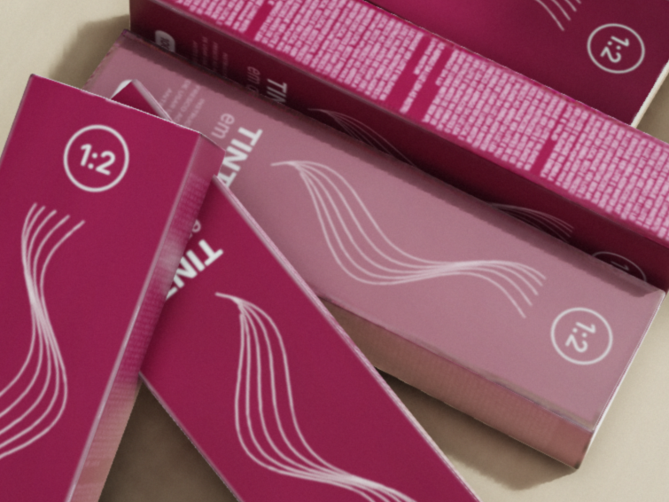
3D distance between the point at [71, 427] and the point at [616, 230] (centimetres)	15.6
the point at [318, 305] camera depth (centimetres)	51.3
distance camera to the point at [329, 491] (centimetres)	50.8
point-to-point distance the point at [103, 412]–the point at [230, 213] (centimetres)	6.3
